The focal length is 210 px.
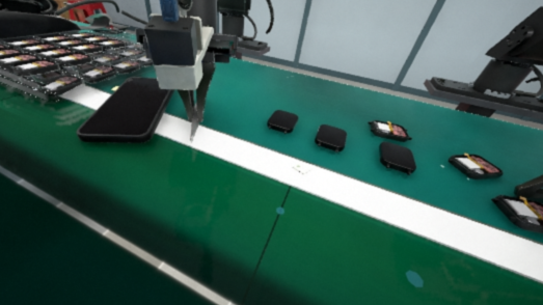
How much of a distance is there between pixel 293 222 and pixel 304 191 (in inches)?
1.56

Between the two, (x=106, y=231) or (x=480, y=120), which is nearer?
(x=106, y=231)

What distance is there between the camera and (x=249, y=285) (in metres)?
0.14

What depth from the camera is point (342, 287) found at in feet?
0.51

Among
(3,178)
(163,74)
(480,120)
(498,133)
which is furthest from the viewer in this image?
(480,120)

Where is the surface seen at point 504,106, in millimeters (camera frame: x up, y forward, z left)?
(95, 458, -455)

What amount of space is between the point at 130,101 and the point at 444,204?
39.4cm

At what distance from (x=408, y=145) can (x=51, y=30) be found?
2.378 feet

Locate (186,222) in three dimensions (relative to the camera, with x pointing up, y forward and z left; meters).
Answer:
(-0.057, 0.170, 0.072)

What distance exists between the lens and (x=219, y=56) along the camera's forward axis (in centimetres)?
25.2

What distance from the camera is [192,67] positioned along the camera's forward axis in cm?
14.8

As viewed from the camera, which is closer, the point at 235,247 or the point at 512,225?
the point at 235,247

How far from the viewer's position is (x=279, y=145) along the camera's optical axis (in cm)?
26.4

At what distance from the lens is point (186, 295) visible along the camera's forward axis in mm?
133

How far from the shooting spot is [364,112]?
37.4cm

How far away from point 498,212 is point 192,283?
11.59 inches

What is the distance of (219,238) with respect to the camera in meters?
0.17
